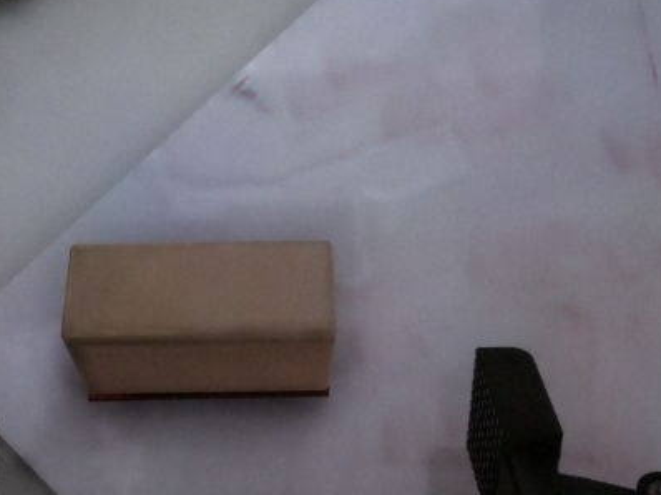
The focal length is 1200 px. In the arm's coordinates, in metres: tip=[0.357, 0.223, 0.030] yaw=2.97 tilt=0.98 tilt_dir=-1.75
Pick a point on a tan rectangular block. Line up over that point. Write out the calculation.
Tan rectangular block: at (180, 347)
Going straight down, the gripper lands at: (230, 490)
Offset right in the picture ≈ -0.008 m
Offset up in the picture ≈ 0.017 m
Picture right, in the arm's axes = (cos(yaw), sin(yaw)) = (cos(2.97), sin(2.97)) = (-0.985, 0.171)
Picture up, in the arm's axes = (-sin(yaw), cos(yaw)) = (-0.171, -0.985)
Move = offset right × picture right + offset up × picture up = -0.008 × (-0.985, 0.171) + 0.017 × (-0.171, -0.985) = (0.005, -0.018) m
Goal = tip + move = (0.357, 0.223) + (0.005, -0.018) = (0.362, 0.205) m
Distance to move = √(0.005² + (-0.018)²) = 0.019 m
Lined up before the move (within 0.02 m)? 0.019 < 0.02, so yes
